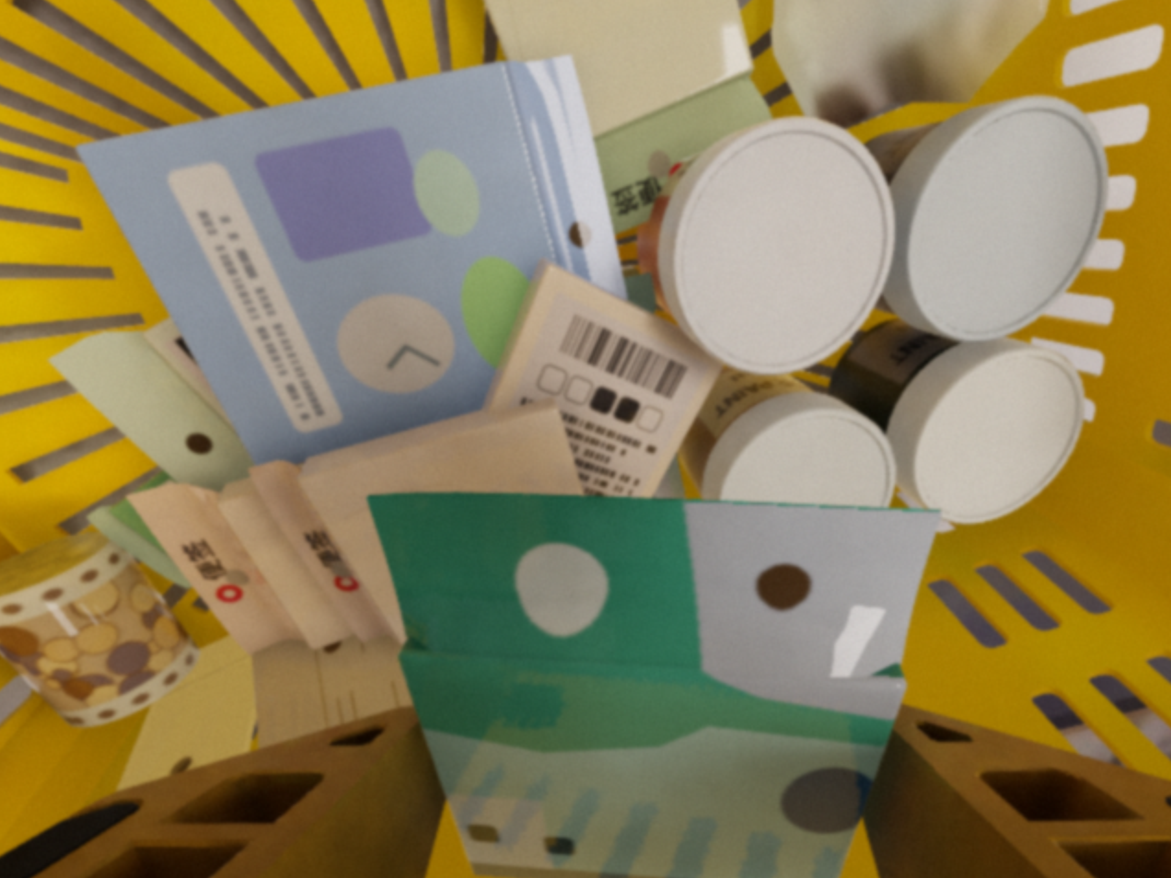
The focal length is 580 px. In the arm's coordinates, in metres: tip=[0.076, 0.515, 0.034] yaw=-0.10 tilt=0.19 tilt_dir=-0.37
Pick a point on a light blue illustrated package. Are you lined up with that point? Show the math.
Light blue illustrated package: at (413, 291)
Where the gripper would land: (588, 479)
Error right in the image: about -0.040 m
Error up in the image: about 0.052 m
Image right, in the arm's axes = (cos(yaw), sin(yaw)) = (cos(-0.10), sin(-0.10)) = (0.995, -0.100)
Image up, in the arm's axes = (-sin(yaw), cos(yaw)) = (0.100, 0.995)
Move = error right * image right + error up * image up = -0.040 * (0.995, -0.100) + 0.052 * (0.100, 0.995) = (-0.035, 0.056) m
Target = tip + move = (0.076, 0.515) + (-0.035, 0.056) = (0.041, 0.571) m
Length of the move = sqrt((-0.035)^2 + 0.056^2) = 0.066 m
Lined up (within 0.02 m)? 0.066 >= 0.02, so no
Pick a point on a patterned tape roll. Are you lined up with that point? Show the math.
Patterned tape roll: at (85, 610)
Where the gripper would land: (588, 479)
Error right in the image: about -0.148 m
Error up in the image: about -0.031 m
Image right, in the arm's axes = (cos(yaw), sin(yaw)) = (cos(-0.10), sin(-0.10)) = (0.995, -0.100)
Image up, in the arm's axes = (-sin(yaw), cos(yaw)) = (0.100, 0.995)
Move = error right * image right + error up * image up = -0.148 * (0.995, -0.100) + (-0.031) * (0.100, 0.995) = (-0.150, -0.016) m
Target = tip + move = (0.076, 0.515) + (-0.150, -0.016) = (-0.074, 0.499) m
Length of the move = sqrt((-0.150)^2 + (-0.016)^2) = 0.151 m
Lined up (within 0.02 m)? 0.151 >= 0.02, so no
